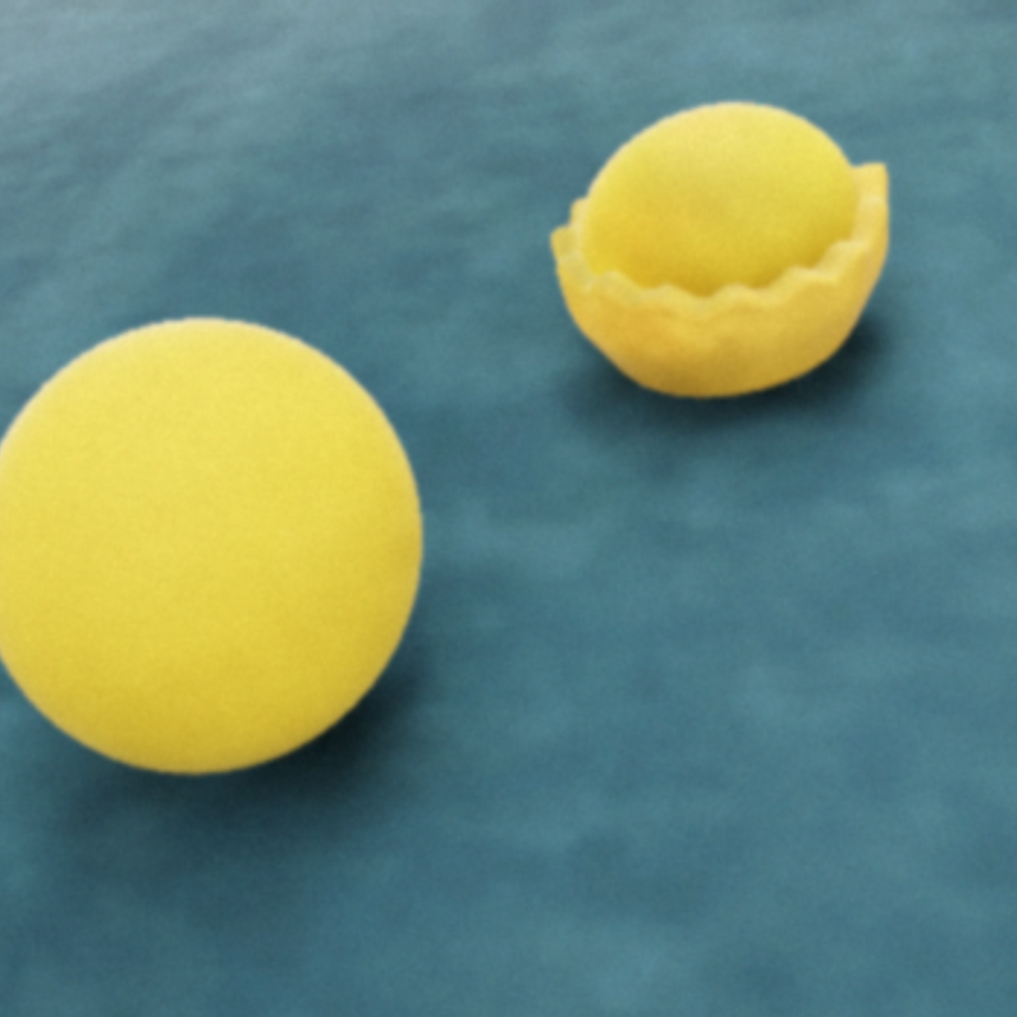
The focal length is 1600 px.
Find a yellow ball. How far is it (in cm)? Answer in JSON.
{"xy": [109, 543], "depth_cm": 15.8}
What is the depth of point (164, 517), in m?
0.157
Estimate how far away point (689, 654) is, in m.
0.185
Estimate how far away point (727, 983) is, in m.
0.148
